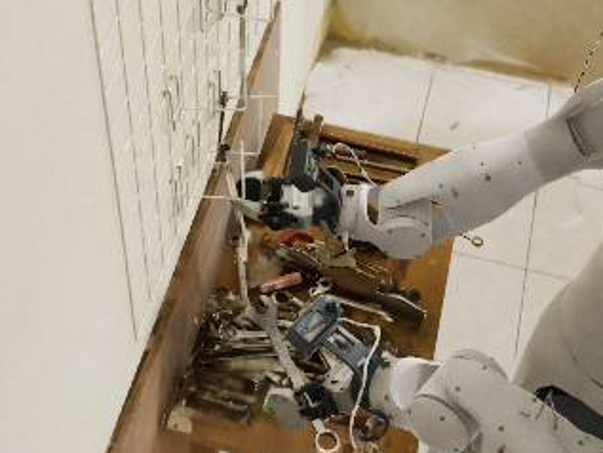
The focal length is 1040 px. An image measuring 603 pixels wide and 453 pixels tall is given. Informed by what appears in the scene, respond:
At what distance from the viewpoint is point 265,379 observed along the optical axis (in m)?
1.559

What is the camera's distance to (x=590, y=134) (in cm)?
141.1

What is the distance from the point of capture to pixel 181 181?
4.580 feet

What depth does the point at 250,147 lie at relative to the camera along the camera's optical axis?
6.092 feet

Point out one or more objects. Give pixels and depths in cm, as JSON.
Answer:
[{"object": "brown rod", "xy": [402, 157], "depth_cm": 187.1}, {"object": "dark tools", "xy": [225, 391], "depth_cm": 153.2}, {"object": "large silver combination wrench", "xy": [291, 374], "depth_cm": 155.0}]

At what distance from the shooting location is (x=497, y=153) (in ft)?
4.760

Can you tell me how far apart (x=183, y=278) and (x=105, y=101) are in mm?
531

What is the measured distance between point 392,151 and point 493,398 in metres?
0.855

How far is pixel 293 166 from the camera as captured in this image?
4.660 feet

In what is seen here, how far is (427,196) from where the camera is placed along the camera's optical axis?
1460 mm

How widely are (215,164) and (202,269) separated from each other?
6.49 inches

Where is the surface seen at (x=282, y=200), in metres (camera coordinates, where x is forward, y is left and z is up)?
(1.500, 0.028, 0.037)

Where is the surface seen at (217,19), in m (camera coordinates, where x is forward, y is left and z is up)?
(1.430, 0.116, 0.284)

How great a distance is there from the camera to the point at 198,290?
1.618m
